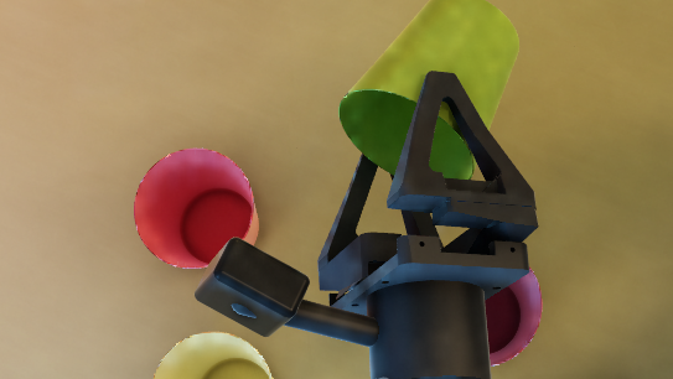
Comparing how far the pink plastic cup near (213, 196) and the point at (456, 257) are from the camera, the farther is the pink plastic cup near (213, 196).
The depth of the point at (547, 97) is 91 centimeters.
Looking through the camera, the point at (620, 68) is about 91 centimeters away.
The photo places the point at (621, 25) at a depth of 92 centimeters.
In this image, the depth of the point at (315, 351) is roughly 90 centimeters.
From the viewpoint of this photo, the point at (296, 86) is 94 centimeters away.
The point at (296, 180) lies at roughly 92 centimeters from the camera.
